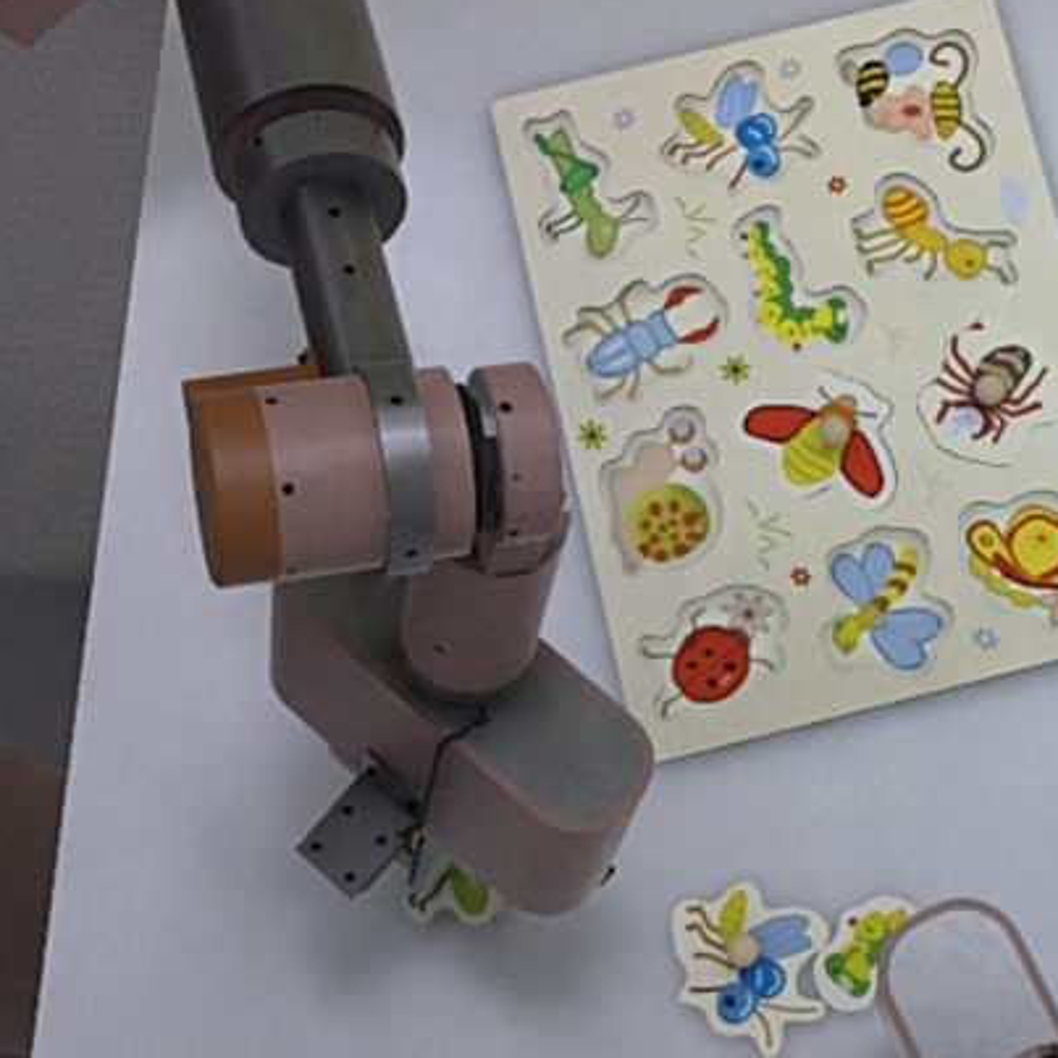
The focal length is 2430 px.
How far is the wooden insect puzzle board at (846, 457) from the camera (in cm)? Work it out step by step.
True size: about 29.8 cm
Edge pixels: (740, 42), (909, 700)
Apparent size = sqrt((909 - 740)^2 + (700 - 42)^2) = 679 px
Distance from the camera = focal length * true size / apparent size = 2430 * 29.8 / 679 = 106.6 cm
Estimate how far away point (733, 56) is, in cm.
106.5
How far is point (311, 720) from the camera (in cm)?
85.3
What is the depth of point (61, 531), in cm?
177.3
